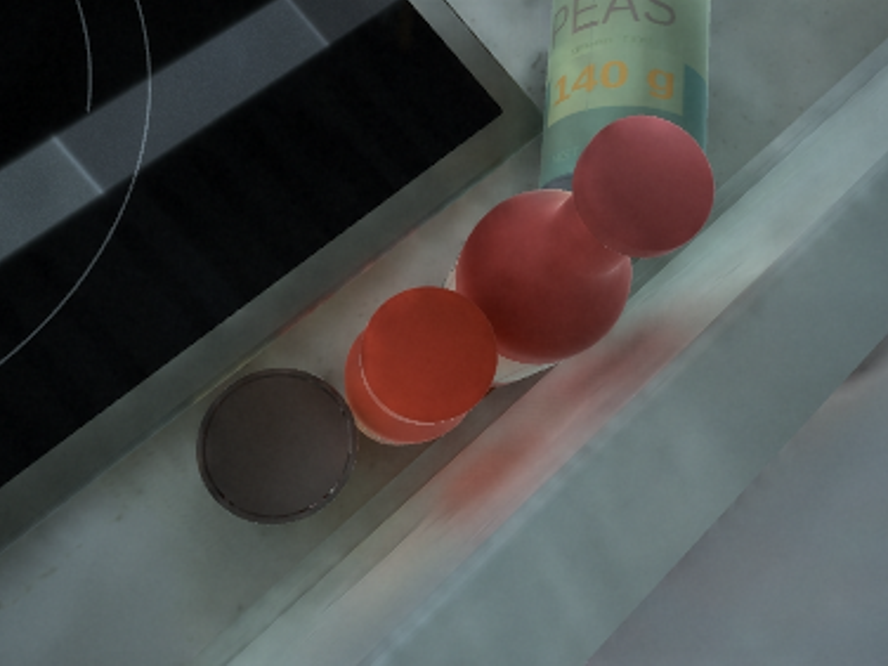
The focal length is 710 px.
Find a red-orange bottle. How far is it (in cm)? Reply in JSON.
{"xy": [405, 341], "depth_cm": 10.4}
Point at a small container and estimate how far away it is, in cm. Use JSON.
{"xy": [284, 416], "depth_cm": 12.8}
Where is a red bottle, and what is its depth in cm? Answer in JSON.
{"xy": [636, 204], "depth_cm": 8.5}
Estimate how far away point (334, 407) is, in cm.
13.0
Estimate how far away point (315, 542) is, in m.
0.170
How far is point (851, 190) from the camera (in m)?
0.102
